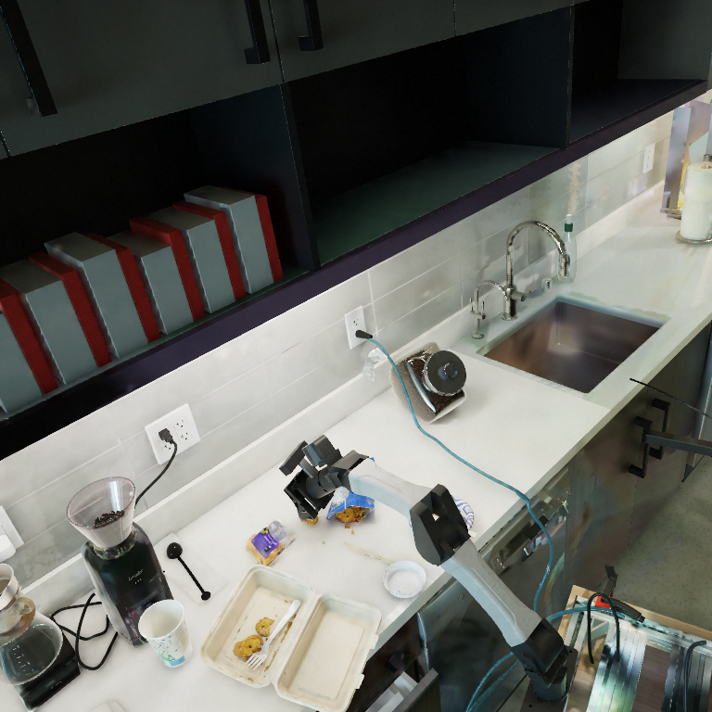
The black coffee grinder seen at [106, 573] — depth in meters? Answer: 1.24
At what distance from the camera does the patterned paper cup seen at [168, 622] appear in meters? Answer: 1.30
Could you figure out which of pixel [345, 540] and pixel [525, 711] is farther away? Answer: pixel [345, 540]
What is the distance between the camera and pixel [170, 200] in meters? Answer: 1.32
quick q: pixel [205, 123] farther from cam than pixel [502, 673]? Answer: No
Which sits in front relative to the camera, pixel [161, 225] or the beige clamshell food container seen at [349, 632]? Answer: pixel [161, 225]
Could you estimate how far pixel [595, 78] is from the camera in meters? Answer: 2.30
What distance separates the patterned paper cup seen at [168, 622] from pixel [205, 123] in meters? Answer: 1.02
